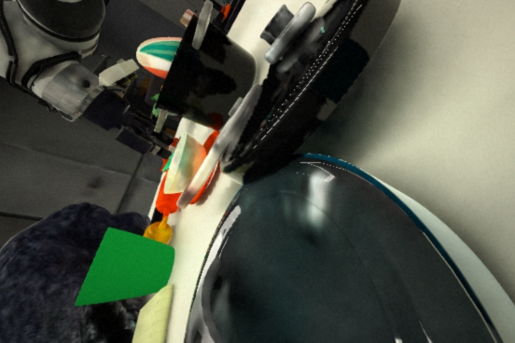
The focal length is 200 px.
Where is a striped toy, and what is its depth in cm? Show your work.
Position in the image: (162, 52)
Opposite edges: (148, 70), (162, 37)
Apparent span = √((162 - 148)² + (70 - 37)²) = 36 px
True span ≈ 3.4 cm
Distance = focal length × true span / apparent span = 200 × 3.4 / 36 = 18.9 cm
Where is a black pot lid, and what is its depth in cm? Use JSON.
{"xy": [259, 122], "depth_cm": 7.9}
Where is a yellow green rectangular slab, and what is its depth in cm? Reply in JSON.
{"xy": [158, 309], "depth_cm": 21.0}
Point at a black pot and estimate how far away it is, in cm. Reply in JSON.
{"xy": [200, 83], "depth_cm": 20.2}
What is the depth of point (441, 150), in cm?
6.4
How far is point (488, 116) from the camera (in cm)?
5.8
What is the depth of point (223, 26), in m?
0.679
